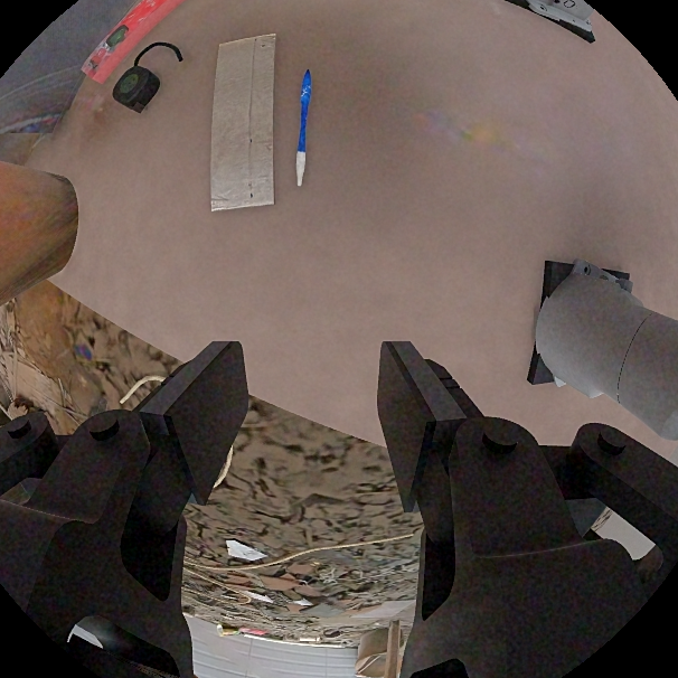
Which sits further from the lens, the spot at (384, 357) or the beige rectangular slab at (251, 104)?

The beige rectangular slab at (251, 104)

which one is more distant the black tape measure at (131, 85) or the spot at (403, 461)

The black tape measure at (131, 85)

Let me know the depth of the spot at (94, 487).

2.1cm

Please compare the spot at (229, 460) and the spot at (602, 325) and say which is nearer to the camera.

The spot at (602, 325)

